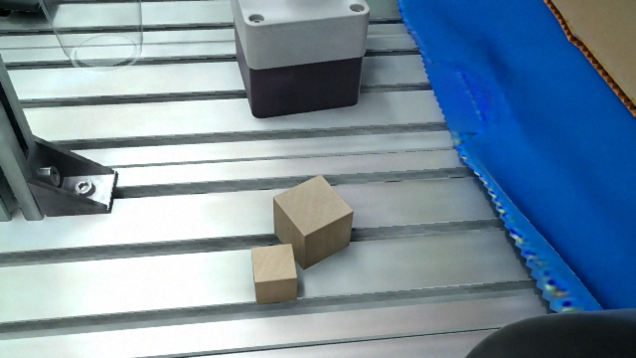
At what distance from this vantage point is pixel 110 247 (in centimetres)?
30.6

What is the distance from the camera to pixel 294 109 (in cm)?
37.5

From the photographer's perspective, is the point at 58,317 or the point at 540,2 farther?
the point at 540,2

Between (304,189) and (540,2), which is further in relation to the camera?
(540,2)

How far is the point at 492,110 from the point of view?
1.267 ft

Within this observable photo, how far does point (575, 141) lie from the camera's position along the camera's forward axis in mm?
369

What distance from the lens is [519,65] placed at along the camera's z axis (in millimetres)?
421

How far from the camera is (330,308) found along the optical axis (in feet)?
0.97

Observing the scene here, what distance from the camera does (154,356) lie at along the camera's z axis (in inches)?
10.46

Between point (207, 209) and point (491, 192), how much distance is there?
15.3 centimetres

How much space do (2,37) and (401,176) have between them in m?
0.30

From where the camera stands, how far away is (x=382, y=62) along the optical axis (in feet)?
1.38

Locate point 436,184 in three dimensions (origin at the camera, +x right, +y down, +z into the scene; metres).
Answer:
(0.068, 0.003, 0.343)

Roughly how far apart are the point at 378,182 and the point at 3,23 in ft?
0.97

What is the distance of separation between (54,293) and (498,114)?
0.910ft

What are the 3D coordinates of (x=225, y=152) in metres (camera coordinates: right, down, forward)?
(-0.055, -0.016, 0.353)

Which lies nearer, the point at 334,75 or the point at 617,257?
the point at 617,257
